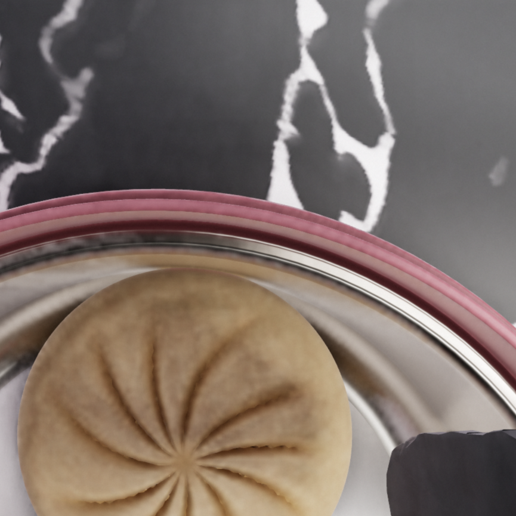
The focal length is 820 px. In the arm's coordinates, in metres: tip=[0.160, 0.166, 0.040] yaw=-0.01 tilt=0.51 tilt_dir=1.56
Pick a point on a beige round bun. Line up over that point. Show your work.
Beige round bun: at (150, 416)
Where the gripper would land: (157, 396)
Offset right in the picture ≈ -0.002 m
Offset up in the picture ≈ -0.003 m
Picture right, in the arm's axes = (cos(yaw), sin(yaw)) = (cos(-0.01), sin(-0.01)) = (1.000, -0.010)
Picture up, in the arm's axes = (-sin(yaw), cos(yaw)) = (0.010, 1.000)
Move = offset right · picture right + offset up · picture up = -0.002 · (1.000, -0.010) + (-0.003) · (0.010, 1.000) = (-0.002, -0.003) m
New position = tip + move = (0.160, 0.166) + (-0.002, -0.003) = (0.158, 0.163) m
Distance to move = √((-0.002)² + (-0.003)²) = 0.004 m
Lined up already (within 0.02 m)? 0.004 < 0.02, so yes
